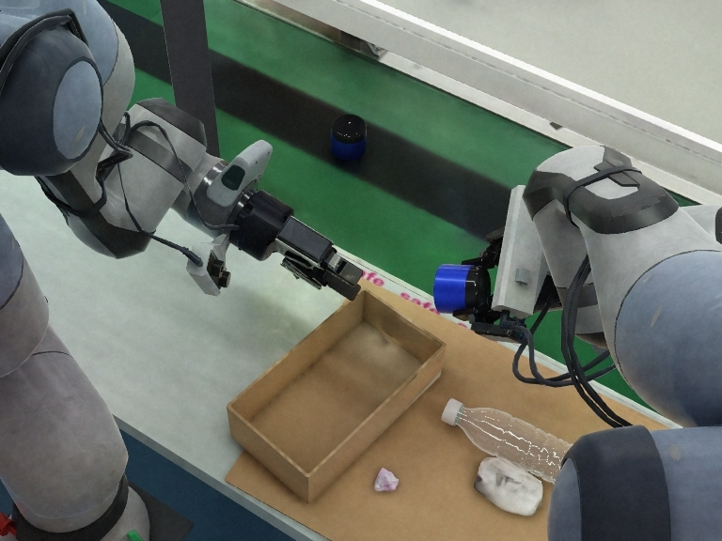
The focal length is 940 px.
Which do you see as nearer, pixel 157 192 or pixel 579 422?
pixel 157 192

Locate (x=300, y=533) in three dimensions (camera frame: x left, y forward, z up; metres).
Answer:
(0.075, 1.166, -0.325)

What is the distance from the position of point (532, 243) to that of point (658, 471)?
51.1 centimetres

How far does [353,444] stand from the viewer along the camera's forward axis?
118.4cm

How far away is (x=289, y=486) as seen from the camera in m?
1.194

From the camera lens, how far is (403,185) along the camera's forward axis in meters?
1.547

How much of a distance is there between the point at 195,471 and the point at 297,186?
20.33 inches

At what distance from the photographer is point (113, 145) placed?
0.814 m

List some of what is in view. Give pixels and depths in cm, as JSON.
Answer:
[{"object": "clear water bottle", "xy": [537, 454], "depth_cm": 118.4}, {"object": "blue cylinder", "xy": [342, 144], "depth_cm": 154.8}, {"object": "brown carton", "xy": [297, 394], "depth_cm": 127.5}, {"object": "blue speaker", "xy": [476, 280], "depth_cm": 108.9}]

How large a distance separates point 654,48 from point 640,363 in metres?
0.602

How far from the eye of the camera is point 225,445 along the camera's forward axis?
4.046 ft

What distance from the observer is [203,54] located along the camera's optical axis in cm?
127.6

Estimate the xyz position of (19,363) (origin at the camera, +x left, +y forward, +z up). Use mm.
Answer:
(274, 758, -74)

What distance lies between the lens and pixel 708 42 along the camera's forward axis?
3.470 ft

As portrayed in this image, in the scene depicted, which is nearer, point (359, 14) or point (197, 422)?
point (359, 14)

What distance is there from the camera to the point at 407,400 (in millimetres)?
1253

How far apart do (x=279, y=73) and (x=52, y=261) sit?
55.1 centimetres

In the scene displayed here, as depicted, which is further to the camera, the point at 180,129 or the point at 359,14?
the point at 359,14
